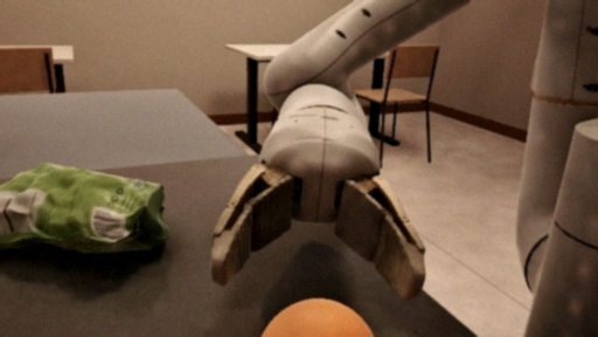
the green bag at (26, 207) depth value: 0.42 m
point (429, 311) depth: 0.37 m
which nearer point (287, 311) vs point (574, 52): point (287, 311)
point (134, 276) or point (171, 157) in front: point (134, 276)
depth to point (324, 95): 0.44 m
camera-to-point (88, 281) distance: 0.40 m
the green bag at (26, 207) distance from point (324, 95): 0.27 m
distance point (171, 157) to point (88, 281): 0.35 m
